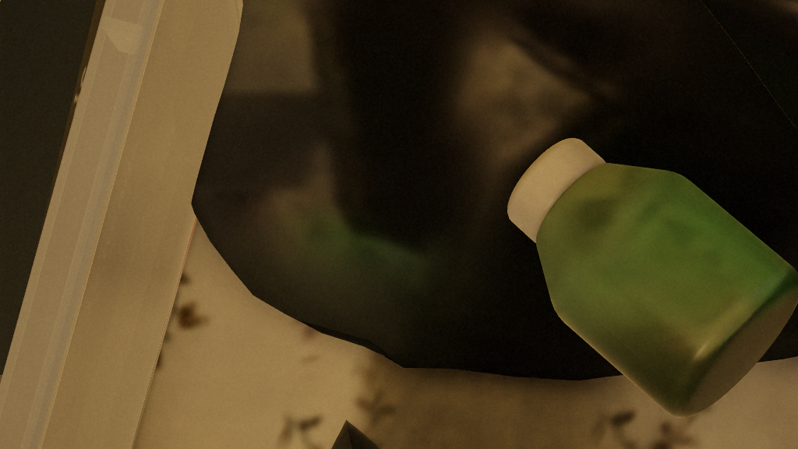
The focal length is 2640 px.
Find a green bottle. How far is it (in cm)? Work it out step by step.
Position in the image: (670, 242)
Edge pixels: (562, 193), (756, 363)
Span in pixels = √((756 − 562)² + (363 − 193)²) = 258 px
Physical span ≈ 7.2 cm
Distance from the camera = focal length × physical span / span in pixels = 2640 × 7.2 / 258 = 73.7 cm
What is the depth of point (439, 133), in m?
0.817
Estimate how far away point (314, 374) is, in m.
0.849
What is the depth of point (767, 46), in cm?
73.6
